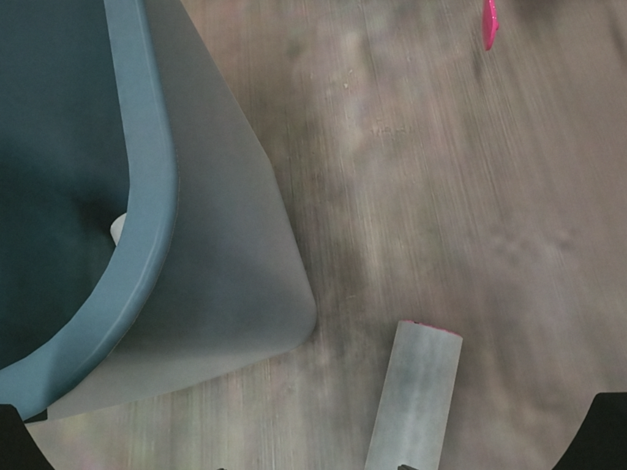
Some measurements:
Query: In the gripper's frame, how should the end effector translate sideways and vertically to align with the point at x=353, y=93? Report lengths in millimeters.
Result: right by 41 / up by 142
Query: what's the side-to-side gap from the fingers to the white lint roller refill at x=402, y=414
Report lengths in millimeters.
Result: right by 55
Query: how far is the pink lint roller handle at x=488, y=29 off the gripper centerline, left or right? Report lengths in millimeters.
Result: right by 115
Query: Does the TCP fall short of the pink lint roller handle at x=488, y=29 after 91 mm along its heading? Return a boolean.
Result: true
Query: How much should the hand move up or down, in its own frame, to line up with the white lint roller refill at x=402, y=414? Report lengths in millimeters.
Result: down by 50
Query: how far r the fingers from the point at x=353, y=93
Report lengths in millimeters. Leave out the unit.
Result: 318
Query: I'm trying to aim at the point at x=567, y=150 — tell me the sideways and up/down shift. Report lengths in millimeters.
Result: right by 201 / up by 97
